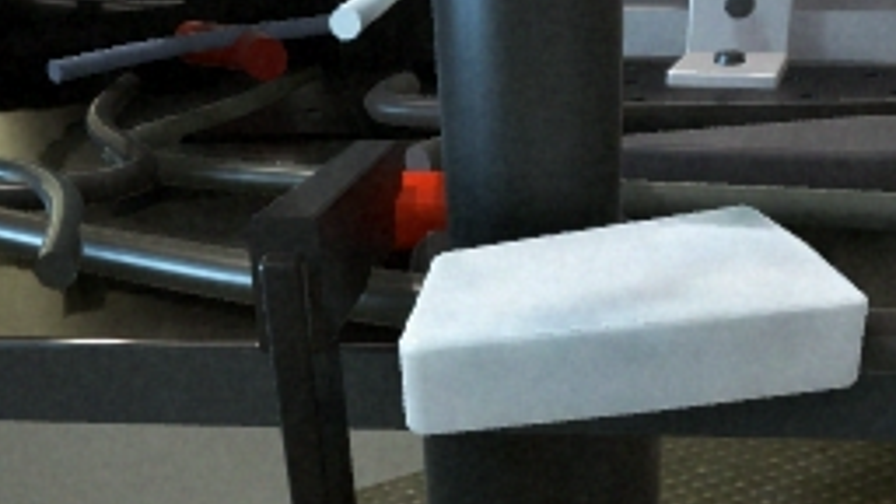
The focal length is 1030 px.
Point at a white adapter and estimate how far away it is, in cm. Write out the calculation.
Pixel: (512, 334)
Edge pixels: (399, 345), (857, 288)
Size in pixels = √((857 − 399)² + (345 − 288)²) = 462 px
Physical size ≈ 6.7 cm
Depth = focal length × physical size / size in pixels = 1030 × 6.7 / 462 = 14.9 cm
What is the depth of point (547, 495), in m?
0.192
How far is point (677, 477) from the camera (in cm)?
144.9
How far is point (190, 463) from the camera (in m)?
1.549
